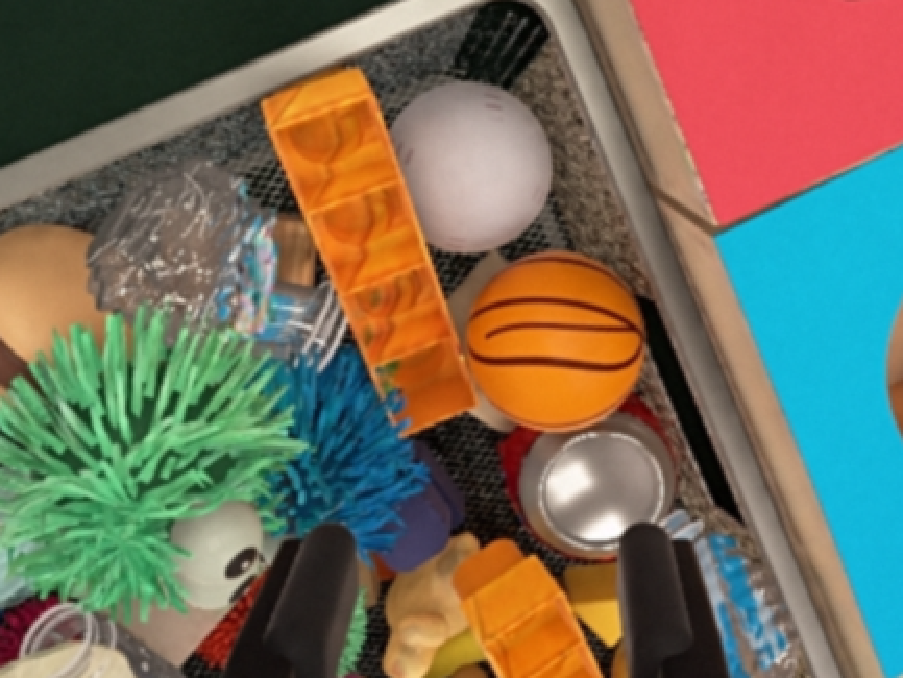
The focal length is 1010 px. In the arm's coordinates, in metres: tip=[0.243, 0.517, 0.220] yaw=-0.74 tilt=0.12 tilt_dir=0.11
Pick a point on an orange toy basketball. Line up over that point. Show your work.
Orange toy basketball: at (559, 357)
Spot straight below the gripper: (476, 332)
Gap right in the picture ≈ 0.025 m
Gap up in the picture ≈ -0.004 m
Picture right, in the arm's axes = (cos(yaw), sin(yaw)) = (cos(-0.74), sin(-0.74)) = (0.738, -0.674)
Picture up, in the arm's axes = (-sin(yaw), cos(yaw)) = (0.674, 0.738)
Move = gap right × picture right + gap up × picture up = 0.025 × (0.738, -0.674) + (-0.004) × (0.674, 0.738) = (0.016, -0.020) m
Goal = tip + move = (0.243, 0.517) + (0.016, -0.020) = (0.259, 0.497) m
Distance to move = √(0.016² + (-0.020)²) = 0.026 m
Lined up before the move (within 0.02 m)? 0.026 ≥ 0.02, so no
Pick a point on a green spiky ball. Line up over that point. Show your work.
Green spiky ball: at (105, 466)
Spot straight below the gripper: (476, 332)
Gap right in the picture ≈ -0.102 m
Gap up in the picture ≈ -0.023 m
Picture right, in the arm's axes = (cos(yaw), sin(yaw)) = (cos(-0.74), sin(-0.74)) = (0.738, -0.674)
Picture up, in the arm's axes = (-sin(yaw), cos(yaw)) = (0.674, 0.738)
Move = gap right × picture right + gap up × picture up = -0.102 × (0.738, -0.674) + (-0.023) × (0.674, 0.738) = (-0.091, 0.052) m
Goal = tip + move = (0.243, 0.517) + (-0.091, 0.052) = (0.152, 0.569) m
Distance to move = √((-0.091)² + 0.052²) = 0.105 m
Lined up before the move (within 0.02 m)? 0.105 ≥ 0.02, so no
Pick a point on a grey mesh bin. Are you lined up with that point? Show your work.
Grey mesh bin: at (370, 34)
Spot straight below the gripper: (476, 332)
Gap right in the picture ≈ -0.030 m
Gap up in the picture ≈ 0.093 m
Picture right, in the arm's axes = (cos(yaw), sin(yaw)) = (cos(-0.74), sin(-0.74)) = (0.738, -0.674)
Picture up, in the arm's axes = (-sin(yaw), cos(yaw)) = (0.674, 0.738)
Move = gap right × picture right + gap up × picture up = -0.030 × (0.738, -0.674) + 0.093 × (0.674, 0.738) = (0.041, 0.089) m
Goal = tip + move = (0.243, 0.517) + (0.041, 0.089) = (0.284, 0.606) m
Distance to move = √(0.041² + 0.089²) = 0.098 m
Lined up (within 0.02 m)? 0.098 ≥ 0.02, so no
